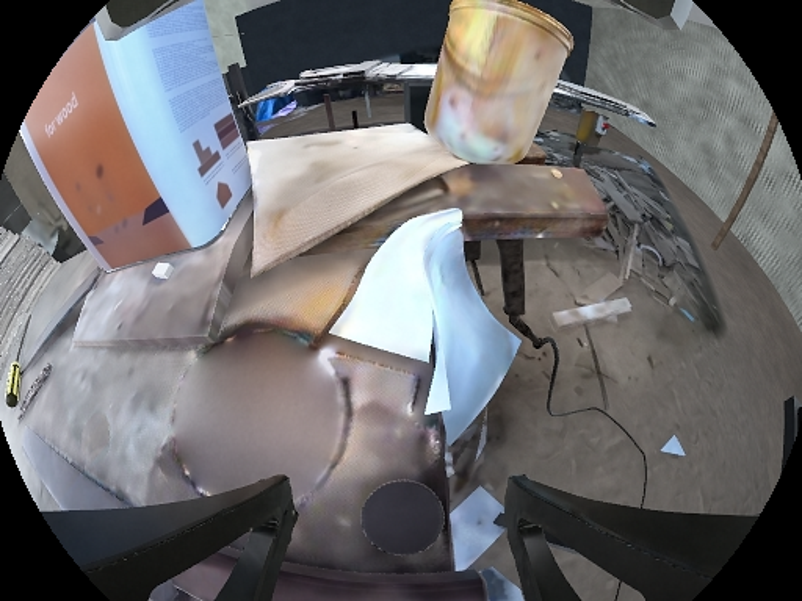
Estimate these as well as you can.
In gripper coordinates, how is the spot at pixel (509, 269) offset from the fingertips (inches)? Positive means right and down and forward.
4.5, -3.3, 8.6
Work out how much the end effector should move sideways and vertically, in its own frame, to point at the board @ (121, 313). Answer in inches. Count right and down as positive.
-8.9, -1.7
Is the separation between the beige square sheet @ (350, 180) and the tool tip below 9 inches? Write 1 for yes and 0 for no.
1
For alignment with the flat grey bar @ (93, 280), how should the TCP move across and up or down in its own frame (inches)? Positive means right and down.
-12.4, -2.9
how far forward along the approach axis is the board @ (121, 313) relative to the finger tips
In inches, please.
3.4
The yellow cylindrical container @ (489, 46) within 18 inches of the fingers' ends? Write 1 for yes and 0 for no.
1
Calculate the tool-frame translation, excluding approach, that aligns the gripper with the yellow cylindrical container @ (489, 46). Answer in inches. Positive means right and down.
2.2, -8.4
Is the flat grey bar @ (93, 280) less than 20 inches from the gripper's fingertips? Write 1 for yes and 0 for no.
1
